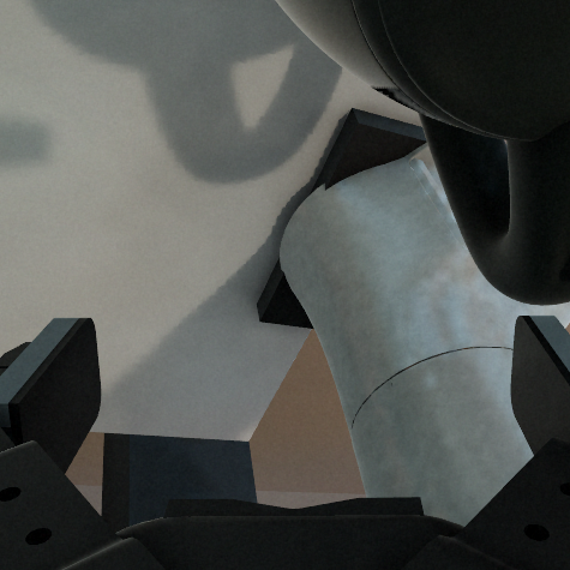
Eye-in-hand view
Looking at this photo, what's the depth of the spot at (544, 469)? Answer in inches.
Approximately 3.3in.
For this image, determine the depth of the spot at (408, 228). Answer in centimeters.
About 40.1cm.
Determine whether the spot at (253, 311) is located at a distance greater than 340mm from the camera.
Yes.
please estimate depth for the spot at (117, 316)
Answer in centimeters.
51.3cm from the camera.
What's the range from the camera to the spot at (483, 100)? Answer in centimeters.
That's 16.2cm.
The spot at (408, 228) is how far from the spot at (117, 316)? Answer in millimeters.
223mm or so.
